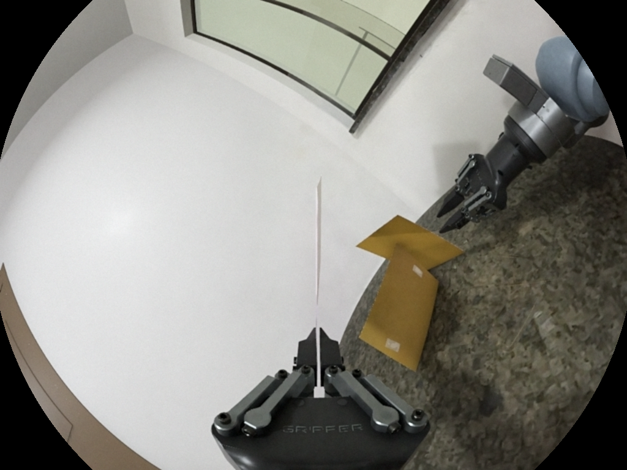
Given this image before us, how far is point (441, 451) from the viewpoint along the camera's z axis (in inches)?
5.37

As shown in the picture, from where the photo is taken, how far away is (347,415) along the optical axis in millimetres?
74

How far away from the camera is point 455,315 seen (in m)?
0.292

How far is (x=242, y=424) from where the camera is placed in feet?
0.217

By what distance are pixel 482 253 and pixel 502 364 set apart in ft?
0.700

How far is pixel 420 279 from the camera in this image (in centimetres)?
36.9

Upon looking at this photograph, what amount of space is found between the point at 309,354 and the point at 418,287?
0.984ft

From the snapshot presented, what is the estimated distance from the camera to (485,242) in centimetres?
32.6

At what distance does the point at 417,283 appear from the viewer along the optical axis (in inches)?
14.25

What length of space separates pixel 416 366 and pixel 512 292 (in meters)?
0.185

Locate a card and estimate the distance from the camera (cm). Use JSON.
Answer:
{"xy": [420, 238], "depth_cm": 36.2}

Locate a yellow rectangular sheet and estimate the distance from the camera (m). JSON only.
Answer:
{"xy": [416, 294], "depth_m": 0.349}

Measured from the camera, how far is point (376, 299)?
31.1 centimetres

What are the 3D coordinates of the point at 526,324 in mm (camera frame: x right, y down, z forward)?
(257, 108, 164)

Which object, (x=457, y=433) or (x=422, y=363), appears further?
(x=422, y=363)

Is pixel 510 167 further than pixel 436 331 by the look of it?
No

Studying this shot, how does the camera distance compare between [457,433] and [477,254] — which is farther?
[477,254]

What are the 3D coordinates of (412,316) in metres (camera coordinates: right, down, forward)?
(0.164, 0.135, 0.325)

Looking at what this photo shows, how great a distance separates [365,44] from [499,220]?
1.860 feet
